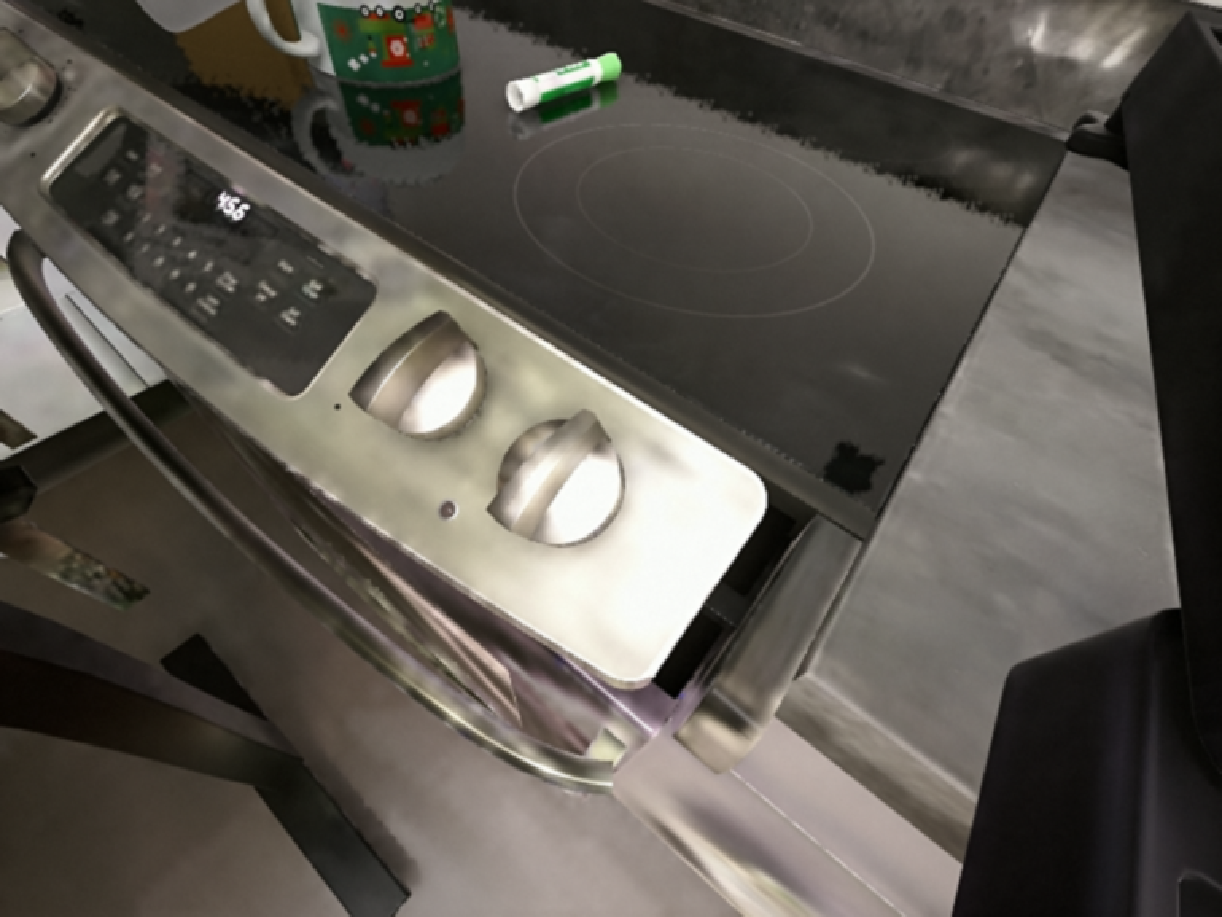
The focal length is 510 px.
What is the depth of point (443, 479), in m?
0.228
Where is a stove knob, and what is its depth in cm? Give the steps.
Pixel: (428, 378)
Edges: (386, 425), (472, 339)
Apparent size = √((472 - 386)² + (425 - 339)²) = 122 px
Physical size ≈ 5.3 cm
Depth = focal length × physical size / apparent size = 510 × 5.3 / 122 = 22.2 cm
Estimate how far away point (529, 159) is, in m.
0.344
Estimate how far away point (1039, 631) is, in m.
0.174
